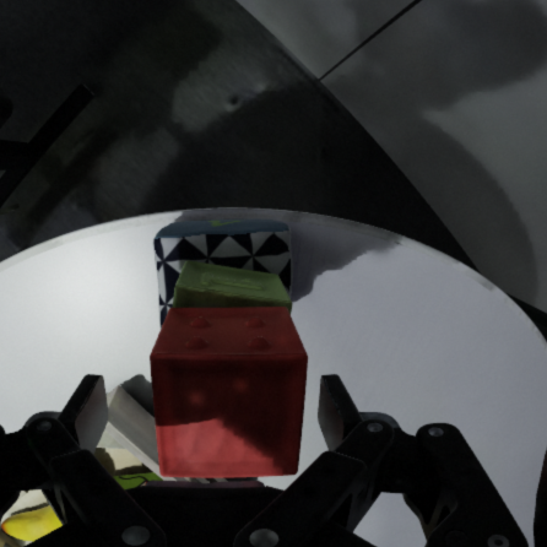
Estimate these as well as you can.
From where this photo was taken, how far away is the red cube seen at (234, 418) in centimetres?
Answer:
approx. 15.0 cm
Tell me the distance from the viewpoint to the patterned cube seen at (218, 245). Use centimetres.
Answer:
approx. 23.9 cm
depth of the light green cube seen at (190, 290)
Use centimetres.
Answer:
approx. 18.9 cm
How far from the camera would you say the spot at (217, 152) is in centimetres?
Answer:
approx. 131.6 cm
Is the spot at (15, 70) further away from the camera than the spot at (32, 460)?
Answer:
yes
